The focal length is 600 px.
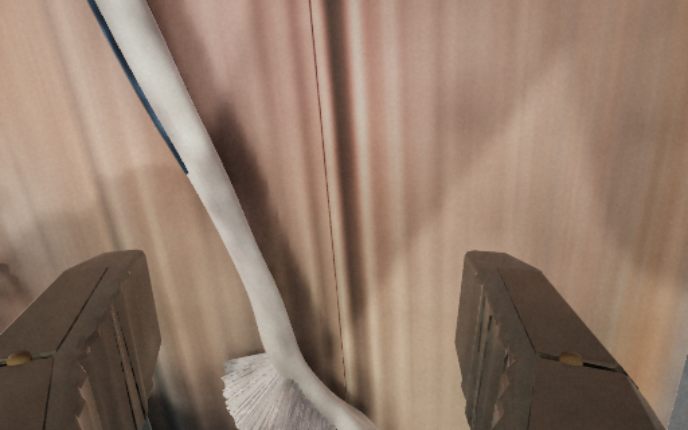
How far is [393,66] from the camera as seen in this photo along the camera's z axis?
0.675 ft

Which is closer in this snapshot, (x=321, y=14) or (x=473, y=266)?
(x=473, y=266)

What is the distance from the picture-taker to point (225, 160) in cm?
22.2

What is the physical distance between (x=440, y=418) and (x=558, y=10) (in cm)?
19.0

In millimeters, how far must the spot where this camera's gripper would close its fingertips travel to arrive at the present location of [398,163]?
104

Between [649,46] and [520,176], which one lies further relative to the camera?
[520,176]

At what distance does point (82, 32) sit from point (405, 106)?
0.367 feet

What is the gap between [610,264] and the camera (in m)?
0.245

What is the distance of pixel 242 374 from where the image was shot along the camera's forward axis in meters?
0.253

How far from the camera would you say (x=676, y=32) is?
0.201 m

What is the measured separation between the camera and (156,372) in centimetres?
27.2

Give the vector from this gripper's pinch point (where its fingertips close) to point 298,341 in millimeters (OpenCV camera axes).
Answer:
(-13, 39, 135)

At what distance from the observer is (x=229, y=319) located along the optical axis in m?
0.258

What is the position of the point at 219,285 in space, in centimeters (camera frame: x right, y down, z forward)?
(-5.2, 2.9, 24.9)

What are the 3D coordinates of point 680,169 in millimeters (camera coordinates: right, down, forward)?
(126, -17, 225)

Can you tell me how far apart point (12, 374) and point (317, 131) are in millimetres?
150

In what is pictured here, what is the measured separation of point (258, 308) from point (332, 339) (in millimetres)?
50

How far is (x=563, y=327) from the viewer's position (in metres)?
0.092

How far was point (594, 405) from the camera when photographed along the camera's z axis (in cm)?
7.5

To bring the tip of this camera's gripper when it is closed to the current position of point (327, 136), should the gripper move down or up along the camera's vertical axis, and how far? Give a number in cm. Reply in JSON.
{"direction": "up", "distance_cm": 4.5}

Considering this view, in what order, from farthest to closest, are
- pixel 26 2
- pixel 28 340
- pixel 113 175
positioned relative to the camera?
pixel 113 175
pixel 26 2
pixel 28 340

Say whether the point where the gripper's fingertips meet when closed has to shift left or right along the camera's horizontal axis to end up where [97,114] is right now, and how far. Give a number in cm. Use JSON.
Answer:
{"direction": "left", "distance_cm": 8.1}

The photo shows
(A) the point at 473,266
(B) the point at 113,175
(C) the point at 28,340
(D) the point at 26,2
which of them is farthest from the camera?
(B) the point at 113,175

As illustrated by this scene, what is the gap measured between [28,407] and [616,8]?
20.0 centimetres

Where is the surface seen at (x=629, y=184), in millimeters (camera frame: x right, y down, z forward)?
(109, -11, 228)

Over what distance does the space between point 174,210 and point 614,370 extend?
0.183 meters

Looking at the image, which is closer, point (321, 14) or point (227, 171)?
point (321, 14)
